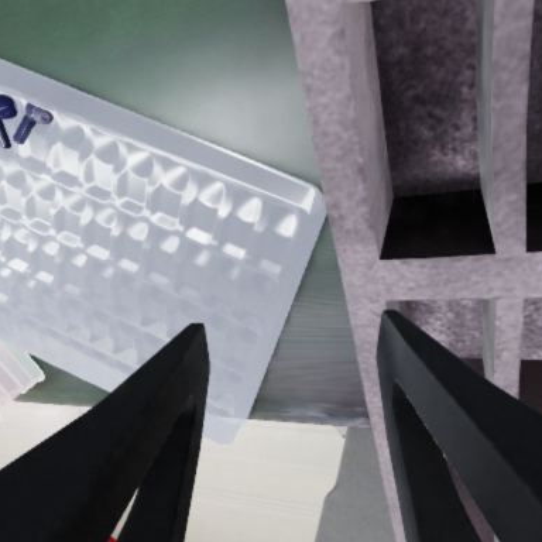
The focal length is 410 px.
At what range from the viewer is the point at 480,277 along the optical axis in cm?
14.9

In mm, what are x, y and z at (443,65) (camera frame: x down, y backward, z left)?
(-91, -168, -76)

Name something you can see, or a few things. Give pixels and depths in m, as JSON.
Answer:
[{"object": "translucent plastic tray", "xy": [206, 247], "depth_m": 0.257}]

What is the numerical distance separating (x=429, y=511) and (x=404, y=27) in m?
0.177

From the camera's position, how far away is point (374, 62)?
170mm

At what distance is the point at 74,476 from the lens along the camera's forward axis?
0.147 feet

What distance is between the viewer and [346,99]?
0.129 metres

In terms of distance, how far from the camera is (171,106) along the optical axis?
0.785 feet

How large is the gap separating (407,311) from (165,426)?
20.4 cm

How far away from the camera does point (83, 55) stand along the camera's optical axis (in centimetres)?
24.0

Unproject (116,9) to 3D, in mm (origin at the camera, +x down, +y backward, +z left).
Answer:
(-145, -218, 83)

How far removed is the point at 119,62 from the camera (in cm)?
23.5

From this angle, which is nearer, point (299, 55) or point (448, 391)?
point (448, 391)

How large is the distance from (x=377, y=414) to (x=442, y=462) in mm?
142

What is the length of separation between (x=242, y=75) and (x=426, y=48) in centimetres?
9.6

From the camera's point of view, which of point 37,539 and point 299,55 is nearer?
point 37,539

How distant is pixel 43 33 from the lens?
24.1cm
